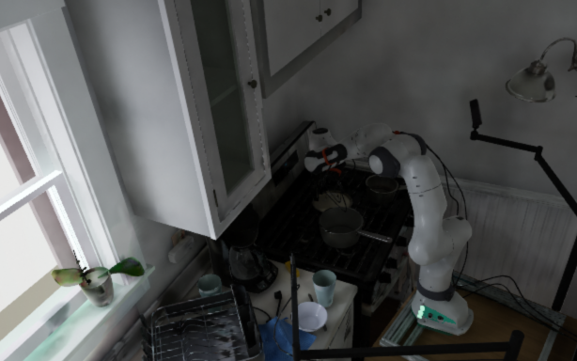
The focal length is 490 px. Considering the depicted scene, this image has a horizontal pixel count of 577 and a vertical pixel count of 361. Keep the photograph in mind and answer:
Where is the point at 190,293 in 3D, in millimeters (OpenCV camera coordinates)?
(-399, 460, 1961)

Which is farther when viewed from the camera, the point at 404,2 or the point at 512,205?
the point at 512,205

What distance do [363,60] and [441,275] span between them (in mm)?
1152

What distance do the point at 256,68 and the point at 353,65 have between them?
0.994 metres

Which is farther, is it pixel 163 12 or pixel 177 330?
pixel 177 330

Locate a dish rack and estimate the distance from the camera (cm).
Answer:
(230, 332), 176.8 cm

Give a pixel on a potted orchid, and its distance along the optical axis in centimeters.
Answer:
(102, 282), 153.3 centimeters

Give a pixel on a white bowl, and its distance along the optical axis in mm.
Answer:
[310,317], 1809 mm

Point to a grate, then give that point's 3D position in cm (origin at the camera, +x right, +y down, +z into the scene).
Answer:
(366, 277), at (31.1, 38.6, 192.0)

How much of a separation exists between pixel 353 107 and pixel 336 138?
220 mm

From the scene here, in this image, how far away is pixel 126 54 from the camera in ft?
4.136

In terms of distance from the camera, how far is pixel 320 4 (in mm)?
1832

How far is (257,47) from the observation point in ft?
4.940

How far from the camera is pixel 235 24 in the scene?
138.4 cm

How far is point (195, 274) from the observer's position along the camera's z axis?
2035mm

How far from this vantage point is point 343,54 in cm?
240.1

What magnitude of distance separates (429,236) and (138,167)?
95.1 centimetres

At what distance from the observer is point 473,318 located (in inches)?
69.88

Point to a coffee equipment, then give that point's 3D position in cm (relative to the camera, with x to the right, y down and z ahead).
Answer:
[245, 266], at (-16.9, 33.9, 190.7)

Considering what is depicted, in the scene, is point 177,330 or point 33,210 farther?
point 177,330

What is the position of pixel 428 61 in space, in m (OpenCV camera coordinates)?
(0.631, -0.537, 2.226)

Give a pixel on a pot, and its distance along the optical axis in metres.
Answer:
[344,227], 2.182 metres

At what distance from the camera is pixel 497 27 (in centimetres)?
202.3
